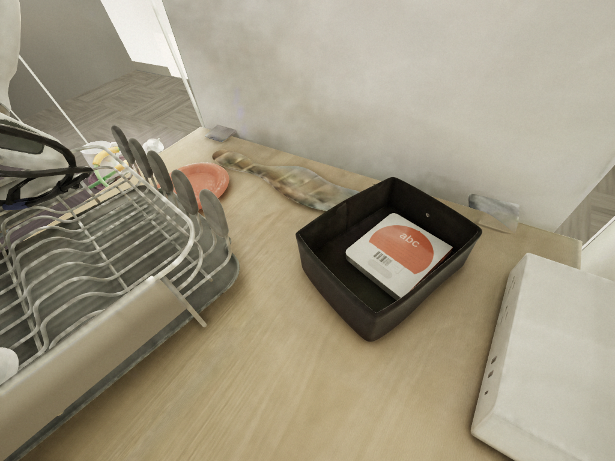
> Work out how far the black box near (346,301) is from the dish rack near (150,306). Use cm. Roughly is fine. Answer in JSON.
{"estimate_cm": 18}
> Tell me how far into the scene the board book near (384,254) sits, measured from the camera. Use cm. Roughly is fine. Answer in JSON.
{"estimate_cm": 34}
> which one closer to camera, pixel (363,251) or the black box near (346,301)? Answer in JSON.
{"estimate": "black box near (346,301)"}
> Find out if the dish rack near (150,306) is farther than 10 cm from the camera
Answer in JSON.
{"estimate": true}
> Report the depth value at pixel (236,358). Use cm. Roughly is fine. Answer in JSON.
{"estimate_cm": 30}
